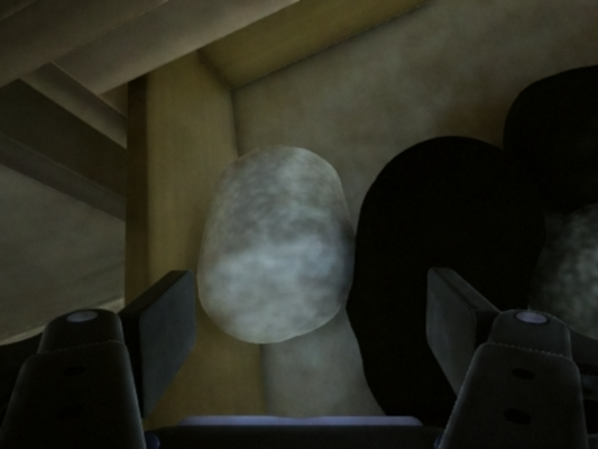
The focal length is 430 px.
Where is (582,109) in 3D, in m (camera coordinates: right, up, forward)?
(0.106, 0.043, 0.156)

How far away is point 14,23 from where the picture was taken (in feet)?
0.465

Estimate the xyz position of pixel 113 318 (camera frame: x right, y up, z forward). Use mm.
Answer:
(-32, -16, 78)

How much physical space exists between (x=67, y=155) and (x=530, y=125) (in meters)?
0.214

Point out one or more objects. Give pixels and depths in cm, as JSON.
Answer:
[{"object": "light grey sock", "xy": [266, 273], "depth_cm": 16.9}]

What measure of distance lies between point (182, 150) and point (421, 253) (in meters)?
0.135

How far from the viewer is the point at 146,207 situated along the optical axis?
0.605 feet

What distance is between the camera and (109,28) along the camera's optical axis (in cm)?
14.8

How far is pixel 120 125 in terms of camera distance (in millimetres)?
223

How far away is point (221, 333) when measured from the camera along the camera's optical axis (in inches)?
8.05

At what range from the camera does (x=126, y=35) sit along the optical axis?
17.8 cm

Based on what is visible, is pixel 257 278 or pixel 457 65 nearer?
pixel 257 278

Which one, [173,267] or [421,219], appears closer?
[421,219]

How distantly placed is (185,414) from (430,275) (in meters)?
0.109

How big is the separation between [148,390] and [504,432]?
7.3 cm

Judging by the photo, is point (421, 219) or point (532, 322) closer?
point (532, 322)

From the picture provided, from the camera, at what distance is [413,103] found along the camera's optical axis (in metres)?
0.246

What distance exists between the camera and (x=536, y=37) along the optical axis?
22.9 centimetres
